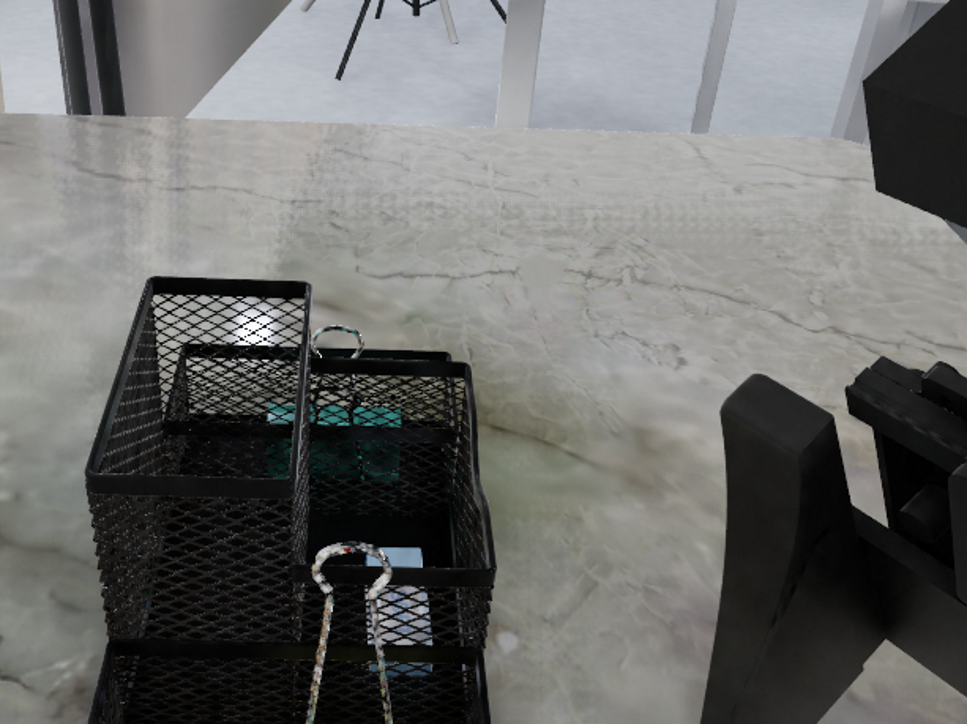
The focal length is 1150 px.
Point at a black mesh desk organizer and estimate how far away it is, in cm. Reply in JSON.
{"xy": [240, 581], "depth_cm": 38.6}
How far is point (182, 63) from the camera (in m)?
1.629
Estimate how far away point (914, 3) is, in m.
1.195
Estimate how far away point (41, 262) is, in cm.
56.7
